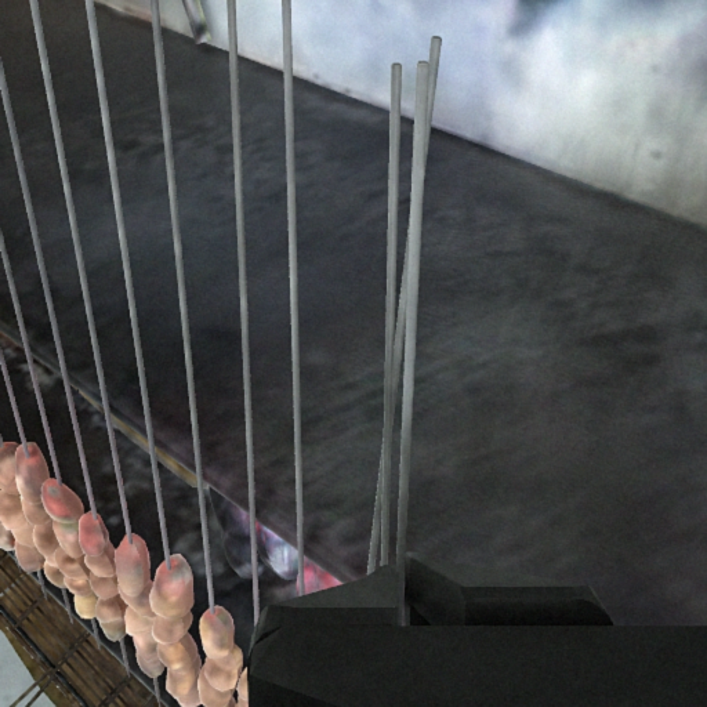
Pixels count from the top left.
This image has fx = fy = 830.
Between the surface at (528, 587) and the surface at (14, 319), the one closer to the camera is the surface at (528, 587).
From the lens, the surface at (611, 247) is about 14.3 inches away.
Of the surface at (130, 243) and the surface at (229, 105), the more remote from the camera is the surface at (229, 105).
The estimated depth of the surface at (641, 14) from the camera is 14.0 inches.
The surface at (229, 105) and the surface at (14, 319) sit about 8.3 inches from each other.
From the surface at (611, 247) to the surface at (638, 75) it is 3.1 inches.
Measured from the camera, the surface at (638, 75) is 14.5 inches away.
